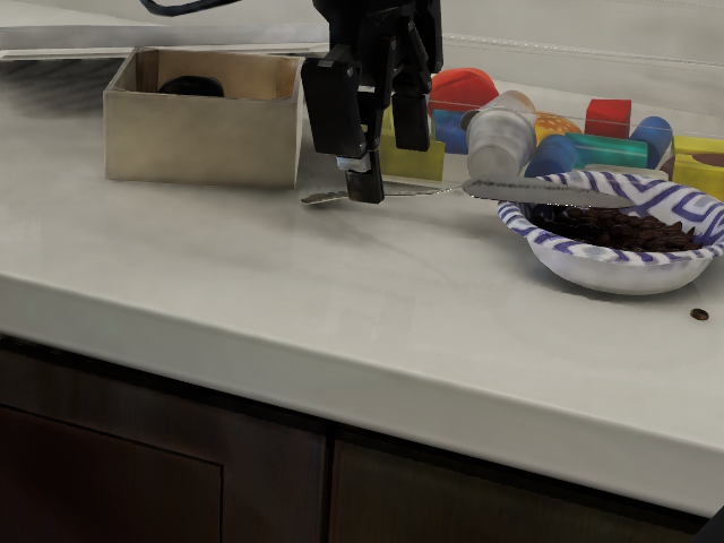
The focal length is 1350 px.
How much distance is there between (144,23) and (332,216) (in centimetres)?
55.2

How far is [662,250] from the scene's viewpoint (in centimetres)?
84.0

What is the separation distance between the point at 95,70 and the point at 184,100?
306mm

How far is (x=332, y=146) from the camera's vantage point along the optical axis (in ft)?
2.544

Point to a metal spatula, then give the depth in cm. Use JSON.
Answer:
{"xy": [526, 188], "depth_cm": 85.6}

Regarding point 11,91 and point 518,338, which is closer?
point 518,338

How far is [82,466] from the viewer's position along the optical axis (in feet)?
2.719

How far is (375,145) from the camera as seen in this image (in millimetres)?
791

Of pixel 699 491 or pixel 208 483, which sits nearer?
pixel 699 491

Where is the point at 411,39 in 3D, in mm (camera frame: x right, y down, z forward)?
(29, -139, 807)

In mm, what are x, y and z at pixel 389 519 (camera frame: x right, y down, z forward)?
(15, 138, 753)

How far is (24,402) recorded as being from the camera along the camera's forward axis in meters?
0.829

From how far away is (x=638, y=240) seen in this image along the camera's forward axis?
864 mm

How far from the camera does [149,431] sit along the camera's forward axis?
0.798 m

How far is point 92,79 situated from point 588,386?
2.054ft

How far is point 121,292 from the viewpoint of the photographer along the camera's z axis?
2.529ft

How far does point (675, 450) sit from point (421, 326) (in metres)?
0.163

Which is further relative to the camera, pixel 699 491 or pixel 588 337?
pixel 588 337
